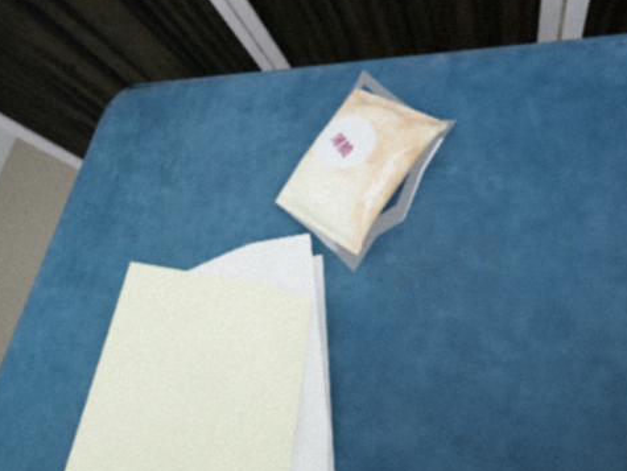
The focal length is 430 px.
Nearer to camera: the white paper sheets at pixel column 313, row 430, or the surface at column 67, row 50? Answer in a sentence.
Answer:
I'd say the white paper sheets at pixel column 313, row 430.
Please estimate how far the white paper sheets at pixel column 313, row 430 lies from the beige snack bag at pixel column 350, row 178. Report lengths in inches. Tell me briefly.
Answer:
~7.4 in
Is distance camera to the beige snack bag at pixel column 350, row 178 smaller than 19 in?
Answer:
yep
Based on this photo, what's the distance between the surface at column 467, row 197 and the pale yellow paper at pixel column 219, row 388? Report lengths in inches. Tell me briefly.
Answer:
roughly 9.8 in
